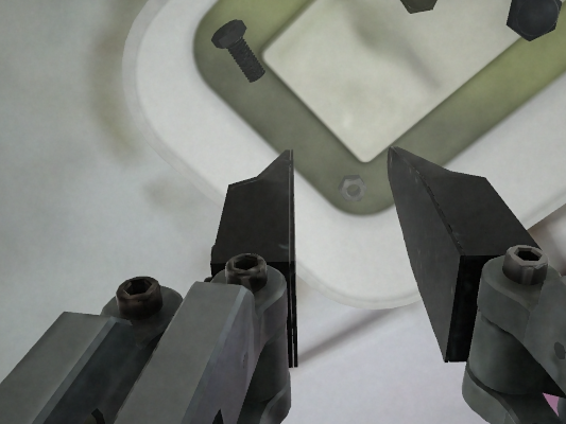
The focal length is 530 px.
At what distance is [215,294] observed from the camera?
0.055 m

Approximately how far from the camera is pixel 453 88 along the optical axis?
0.192 meters

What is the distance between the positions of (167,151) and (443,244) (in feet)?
0.323

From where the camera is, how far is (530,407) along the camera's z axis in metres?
0.069

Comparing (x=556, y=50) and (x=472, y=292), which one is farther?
(x=556, y=50)

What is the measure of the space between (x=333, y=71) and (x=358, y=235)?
2.54 inches

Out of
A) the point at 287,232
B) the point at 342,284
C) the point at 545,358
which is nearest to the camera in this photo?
the point at 545,358

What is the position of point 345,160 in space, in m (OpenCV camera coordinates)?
(0.025, -0.020, 0.209)

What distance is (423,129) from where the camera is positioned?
0.665ft

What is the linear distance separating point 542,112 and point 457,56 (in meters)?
0.037

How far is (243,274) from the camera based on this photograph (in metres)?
0.065

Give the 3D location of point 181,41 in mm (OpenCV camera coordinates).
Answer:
(-33, -56, 175)

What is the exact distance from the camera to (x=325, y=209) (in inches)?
8.34

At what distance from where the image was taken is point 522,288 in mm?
65

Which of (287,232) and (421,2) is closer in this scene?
(287,232)

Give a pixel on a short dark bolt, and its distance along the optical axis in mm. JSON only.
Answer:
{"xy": [244, 55], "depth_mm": 183}

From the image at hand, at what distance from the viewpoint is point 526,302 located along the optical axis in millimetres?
63

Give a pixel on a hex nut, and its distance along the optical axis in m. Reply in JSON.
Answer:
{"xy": [359, 195], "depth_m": 0.211}

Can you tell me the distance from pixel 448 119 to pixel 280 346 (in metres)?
0.155
